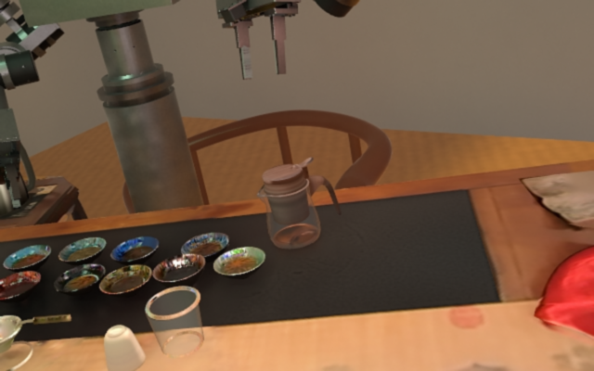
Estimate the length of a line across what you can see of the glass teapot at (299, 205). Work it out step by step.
Physical size ≈ 13.8 cm
Endpoints: (287, 164), (311, 242)
Size in the image = √((311 − 287)² + (242 − 164)²) = 82 px
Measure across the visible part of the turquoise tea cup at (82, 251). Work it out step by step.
Physical size ≈ 8.6 cm
Endpoints: (58, 257), (104, 247)
Size in the image = √((104 − 58)² + (257 − 247)²) = 47 px
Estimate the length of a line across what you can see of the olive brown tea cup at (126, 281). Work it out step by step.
Physical size ≈ 8.2 cm
Endpoints: (102, 290), (152, 273)
Size in the image = √((152 − 102)² + (290 − 273)²) = 53 px
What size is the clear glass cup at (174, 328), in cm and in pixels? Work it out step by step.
Physical size ≈ 9.8 cm
Endpoints: (171, 287), (177, 358)
Size in the image = √((177 − 171)² + (358 − 287)²) = 71 px
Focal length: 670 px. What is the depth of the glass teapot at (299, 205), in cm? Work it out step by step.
Depth = focal length × physical size / size in the image = 670 × 13.8 / 82 = 112.8 cm
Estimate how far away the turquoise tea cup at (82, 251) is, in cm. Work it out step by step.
Depth = focal length × physical size / size in the image = 670 × 8.6 / 47 = 122.6 cm
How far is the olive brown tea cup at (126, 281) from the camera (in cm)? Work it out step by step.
Depth = focal length × physical size / size in the image = 670 × 8.2 / 53 = 103.7 cm
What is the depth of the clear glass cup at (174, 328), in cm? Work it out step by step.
Depth = focal length × physical size / size in the image = 670 × 9.8 / 71 = 92.5 cm
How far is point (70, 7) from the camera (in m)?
1.336
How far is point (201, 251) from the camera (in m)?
1.154
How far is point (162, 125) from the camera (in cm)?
144.6
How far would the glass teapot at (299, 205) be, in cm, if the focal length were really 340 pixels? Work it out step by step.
Depth = focal length × physical size / size in the image = 340 × 13.8 / 82 = 57.2 cm
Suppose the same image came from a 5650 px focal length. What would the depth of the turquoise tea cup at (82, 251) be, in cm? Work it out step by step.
Depth = focal length × physical size / size in the image = 5650 × 8.6 / 47 = 1033.8 cm
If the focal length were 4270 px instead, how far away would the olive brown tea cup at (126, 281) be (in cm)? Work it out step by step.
Depth = focal length × physical size / size in the image = 4270 × 8.2 / 53 = 660.6 cm
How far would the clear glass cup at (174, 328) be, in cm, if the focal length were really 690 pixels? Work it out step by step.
Depth = focal length × physical size / size in the image = 690 × 9.8 / 71 = 95.2 cm
